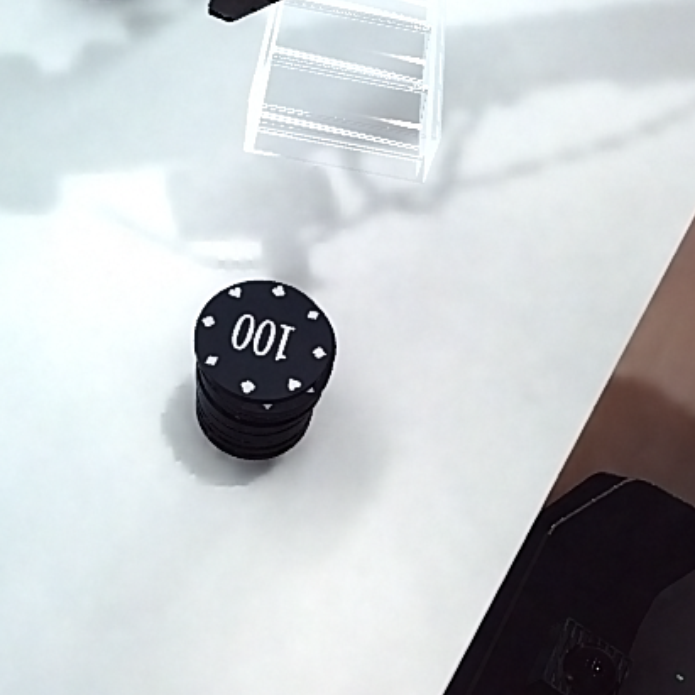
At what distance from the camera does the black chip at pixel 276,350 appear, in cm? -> Roughly 23.1 cm.
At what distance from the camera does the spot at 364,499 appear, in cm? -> Roughly 26.9 cm.
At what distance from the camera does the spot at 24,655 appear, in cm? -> Roughly 23.1 cm.
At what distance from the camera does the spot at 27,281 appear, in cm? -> Roughly 28.6 cm.
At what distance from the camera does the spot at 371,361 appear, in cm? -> Roughly 29.4 cm.
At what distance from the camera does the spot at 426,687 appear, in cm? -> Roughly 24.5 cm.
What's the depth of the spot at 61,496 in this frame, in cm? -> Depth: 25.3 cm.
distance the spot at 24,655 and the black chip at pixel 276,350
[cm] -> Looks like 10.7 cm.
